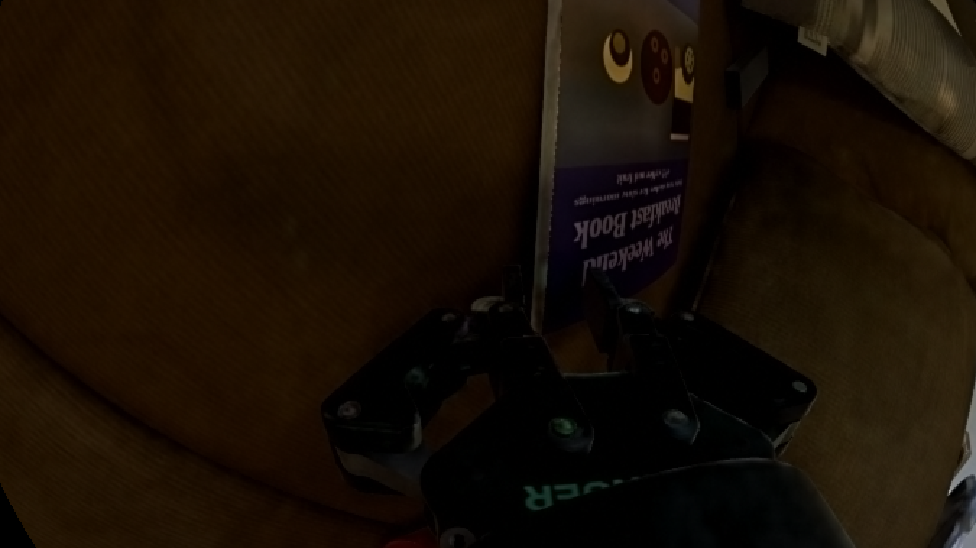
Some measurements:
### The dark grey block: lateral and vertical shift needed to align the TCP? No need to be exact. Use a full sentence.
Move 24 cm to the right and 14 cm up to align with the dark grey block.

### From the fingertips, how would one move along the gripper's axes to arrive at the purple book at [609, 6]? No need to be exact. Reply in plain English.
3 cm to the right, 13 cm up and 2 cm forward, gripper frame.

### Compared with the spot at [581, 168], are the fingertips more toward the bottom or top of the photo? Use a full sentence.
The fingertips are closer to the bottom edge than the spot at [581, 168].

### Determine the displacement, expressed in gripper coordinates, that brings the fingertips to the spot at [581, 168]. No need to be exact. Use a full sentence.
It's 1 cm to the right, 5 cm up and 1 cm forward in the gripper's frame.

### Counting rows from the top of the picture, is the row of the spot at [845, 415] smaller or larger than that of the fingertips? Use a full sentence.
The row number is larger for the spot at [845, 415].

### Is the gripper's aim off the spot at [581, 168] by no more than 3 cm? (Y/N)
N

